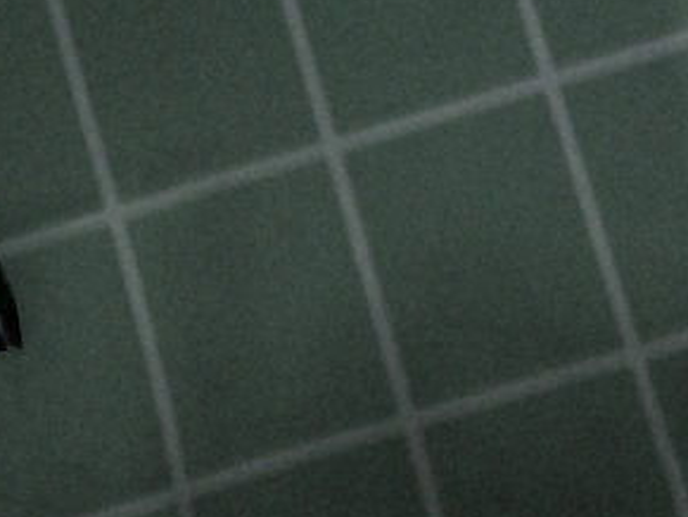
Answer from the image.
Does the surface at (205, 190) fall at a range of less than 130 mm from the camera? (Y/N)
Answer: N
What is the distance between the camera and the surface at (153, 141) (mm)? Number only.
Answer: 280
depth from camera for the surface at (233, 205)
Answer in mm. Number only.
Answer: 276
